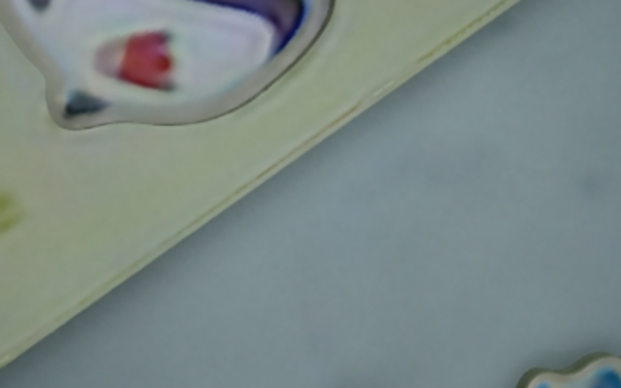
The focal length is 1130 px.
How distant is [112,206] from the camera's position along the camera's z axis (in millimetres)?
185

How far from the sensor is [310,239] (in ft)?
0.663

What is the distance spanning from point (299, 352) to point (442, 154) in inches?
1.75

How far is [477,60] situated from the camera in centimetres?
20.6

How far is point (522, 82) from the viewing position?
8.25 inches

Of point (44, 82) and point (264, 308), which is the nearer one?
point (44, 82)

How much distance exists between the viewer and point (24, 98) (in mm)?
179

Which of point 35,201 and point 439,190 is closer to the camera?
point 35,201

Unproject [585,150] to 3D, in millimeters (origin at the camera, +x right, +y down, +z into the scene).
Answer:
(52, -8, 215)

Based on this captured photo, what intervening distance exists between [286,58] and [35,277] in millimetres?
56

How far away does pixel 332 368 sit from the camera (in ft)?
0.676

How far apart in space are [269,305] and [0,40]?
0.066 m

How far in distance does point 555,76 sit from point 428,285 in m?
0.046

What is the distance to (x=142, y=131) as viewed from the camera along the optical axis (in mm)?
185

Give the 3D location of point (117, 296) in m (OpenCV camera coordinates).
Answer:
(-0.033, 0.018, 0.194)

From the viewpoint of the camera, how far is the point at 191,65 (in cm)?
19.0

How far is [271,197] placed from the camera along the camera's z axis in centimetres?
19.9

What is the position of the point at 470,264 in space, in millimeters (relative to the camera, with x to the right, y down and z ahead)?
(30, 13, 211)

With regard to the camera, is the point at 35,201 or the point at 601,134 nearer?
the point at 35,201

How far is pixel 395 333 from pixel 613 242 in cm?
4.7
